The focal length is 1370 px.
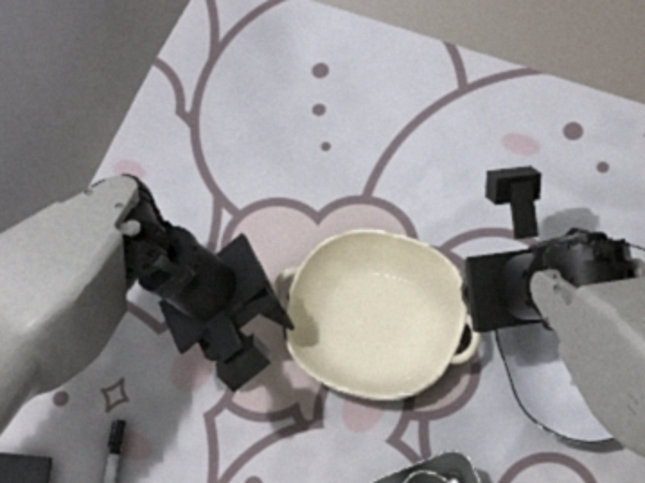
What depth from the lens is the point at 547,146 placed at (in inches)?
55.19

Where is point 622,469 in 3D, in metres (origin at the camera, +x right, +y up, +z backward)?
(0.280, -0.213, -1.269)

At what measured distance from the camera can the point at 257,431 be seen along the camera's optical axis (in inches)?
52.00

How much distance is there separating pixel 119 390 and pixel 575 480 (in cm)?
45.2

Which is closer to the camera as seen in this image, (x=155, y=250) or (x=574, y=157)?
(x=155, y=250)

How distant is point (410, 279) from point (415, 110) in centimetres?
18.9

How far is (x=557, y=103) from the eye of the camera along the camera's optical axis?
4.654 feet

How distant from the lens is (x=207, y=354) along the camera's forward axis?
121.7 centimetres

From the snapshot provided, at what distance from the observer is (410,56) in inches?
57.39

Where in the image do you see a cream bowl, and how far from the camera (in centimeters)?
(396,288), 135.7 centimeters

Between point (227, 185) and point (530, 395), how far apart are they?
0.38 meters

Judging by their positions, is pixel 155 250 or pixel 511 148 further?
pixel 511 148

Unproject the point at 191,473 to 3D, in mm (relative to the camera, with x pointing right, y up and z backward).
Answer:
(-127, -224, -1312)

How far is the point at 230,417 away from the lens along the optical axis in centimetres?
132.9

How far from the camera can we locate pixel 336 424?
1315mm

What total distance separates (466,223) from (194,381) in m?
0.31

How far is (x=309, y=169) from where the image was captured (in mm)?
1421
